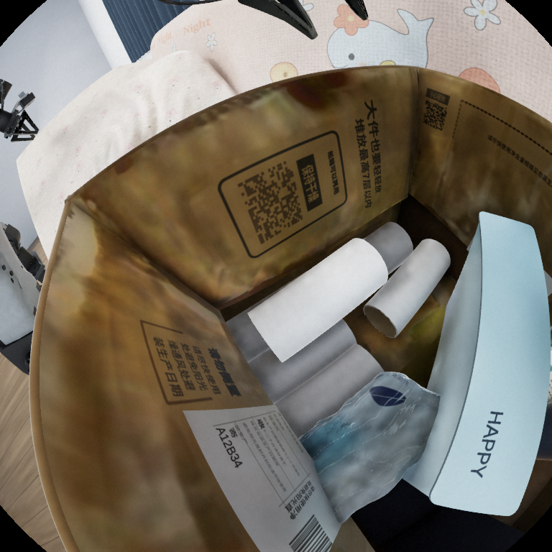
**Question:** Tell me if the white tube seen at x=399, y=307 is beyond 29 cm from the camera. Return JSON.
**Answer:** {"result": false}

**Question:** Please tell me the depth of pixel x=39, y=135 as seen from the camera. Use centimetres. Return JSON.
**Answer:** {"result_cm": 44.8}

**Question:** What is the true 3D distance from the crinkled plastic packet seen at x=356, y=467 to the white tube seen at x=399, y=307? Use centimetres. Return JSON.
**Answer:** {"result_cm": 12.4}

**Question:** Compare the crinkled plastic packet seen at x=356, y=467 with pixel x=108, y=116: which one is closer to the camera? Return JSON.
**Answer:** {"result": "crinkled plastic packet seen at x=356, y=467"}

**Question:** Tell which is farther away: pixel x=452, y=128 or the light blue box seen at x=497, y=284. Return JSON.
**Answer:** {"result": "pixel x=452, y=128"}

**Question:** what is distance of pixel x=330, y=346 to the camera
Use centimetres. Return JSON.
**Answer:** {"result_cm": 17.5}

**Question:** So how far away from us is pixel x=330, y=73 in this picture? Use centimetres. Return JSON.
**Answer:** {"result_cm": 10.3}

